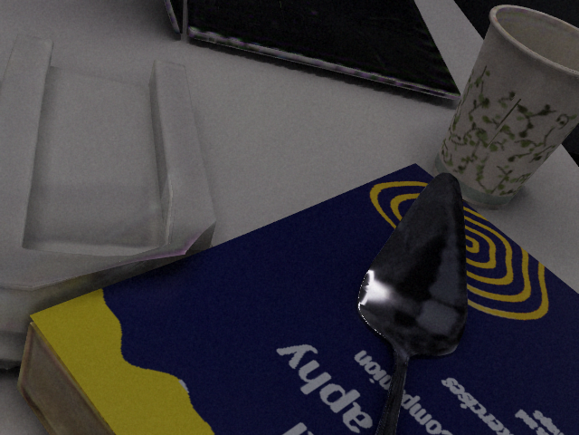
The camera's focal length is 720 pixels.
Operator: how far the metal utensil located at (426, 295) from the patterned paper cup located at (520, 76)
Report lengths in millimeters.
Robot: 180
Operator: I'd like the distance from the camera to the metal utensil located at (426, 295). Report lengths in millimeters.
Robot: 317
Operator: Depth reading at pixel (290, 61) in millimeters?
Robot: 561
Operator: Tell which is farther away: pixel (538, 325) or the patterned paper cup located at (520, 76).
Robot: patterned paper cup located at (520, 76)
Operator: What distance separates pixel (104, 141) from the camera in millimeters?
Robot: 382
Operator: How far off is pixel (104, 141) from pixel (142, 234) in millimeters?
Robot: 81
